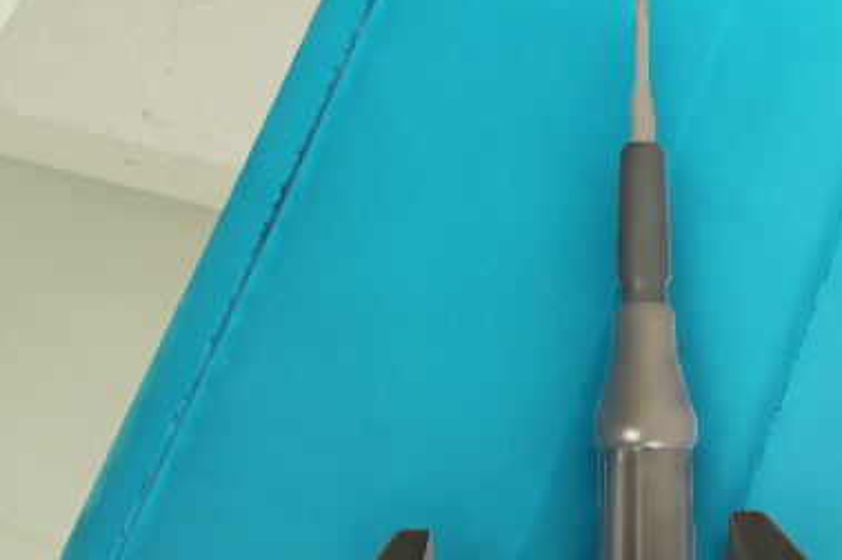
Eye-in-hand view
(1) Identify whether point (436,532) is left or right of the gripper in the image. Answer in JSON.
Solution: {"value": "left"}
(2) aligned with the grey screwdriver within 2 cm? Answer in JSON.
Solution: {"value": true}
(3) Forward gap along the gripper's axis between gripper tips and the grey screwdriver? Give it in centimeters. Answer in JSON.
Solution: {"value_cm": 1.1}
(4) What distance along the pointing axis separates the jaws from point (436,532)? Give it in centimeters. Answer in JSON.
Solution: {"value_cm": 1.4}
